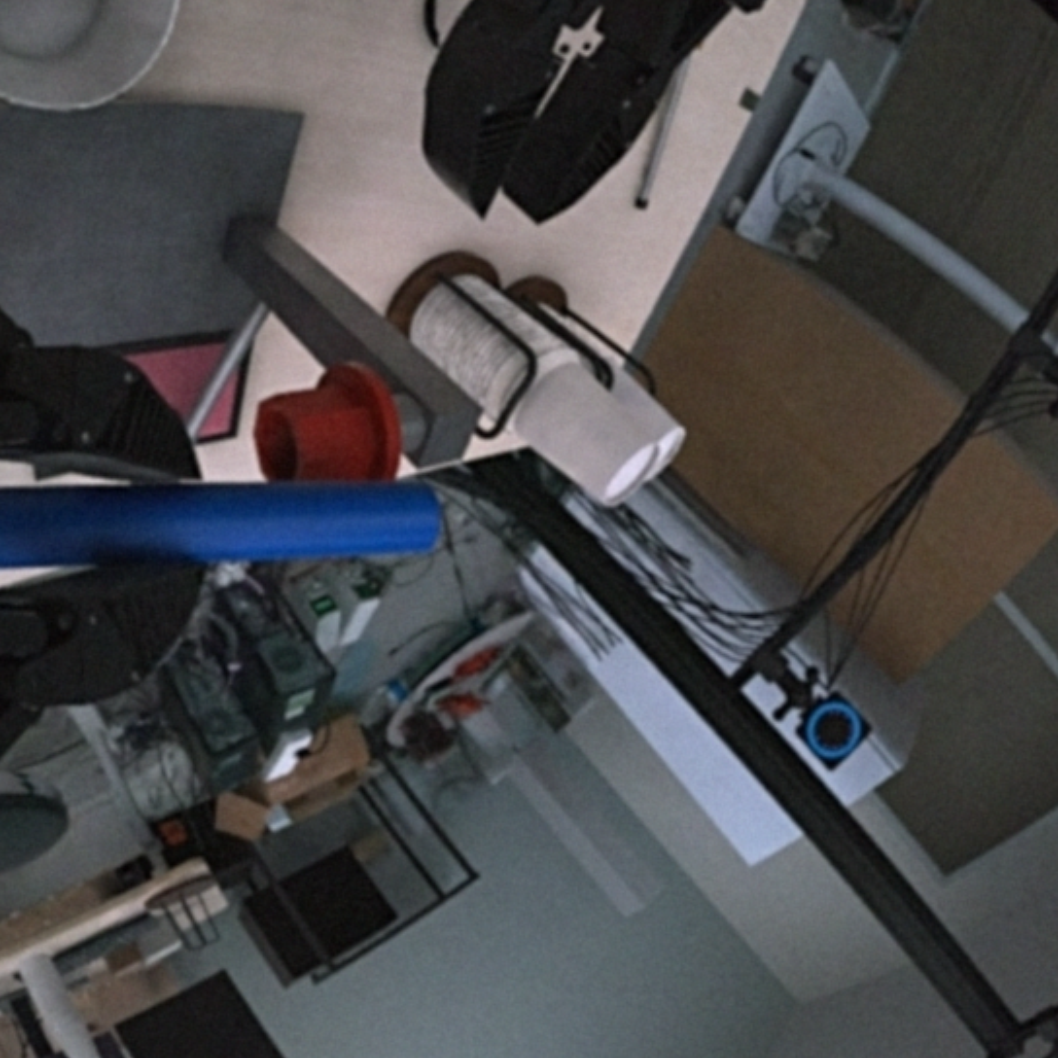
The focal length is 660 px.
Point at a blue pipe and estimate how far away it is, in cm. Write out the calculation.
Location: (391, 508)
Edges: (195, 482), (197, 561)
Span in pixels = sqrt((197 - 195)^2 + (561 - 482)^2) = 79 px
Real span: about 2.2 cm
Distance from the camera = focal length * real span / span in pixels = 660 * 2.2 / 79 = 18.4 cm
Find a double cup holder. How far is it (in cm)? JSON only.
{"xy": [423, 284], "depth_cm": 44.3}
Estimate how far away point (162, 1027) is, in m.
1.113
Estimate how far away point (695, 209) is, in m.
0.591
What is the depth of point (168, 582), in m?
0.154
